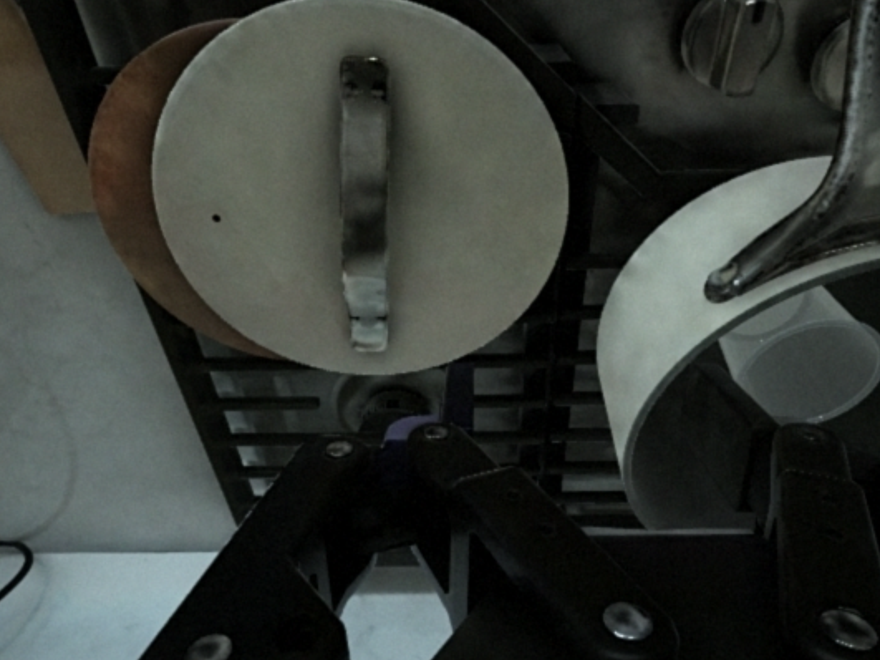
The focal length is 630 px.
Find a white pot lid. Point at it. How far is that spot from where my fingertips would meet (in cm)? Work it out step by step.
Where the fingertips would meet: at (578, 386), depth ≈ 17.2 cm
White pot lid: at (355, 151), depth ≈ 27.1 cm
Forward = object depth - fingertip depth = 27.1 - 17.2 = 9.9 cm
Right of the fingertips ≈ -7.7 cm
Down from the fingertips ≈ -9.6 cm
Straight-line distance = sqrt(forward^2 + right^2 + down^2) = sqrt(9.9^2 + (-7.7)^2 + (-9.6)^2) = 15.8 cm
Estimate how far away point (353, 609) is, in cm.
56.3
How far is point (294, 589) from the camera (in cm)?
8.3
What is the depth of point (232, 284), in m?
0.328
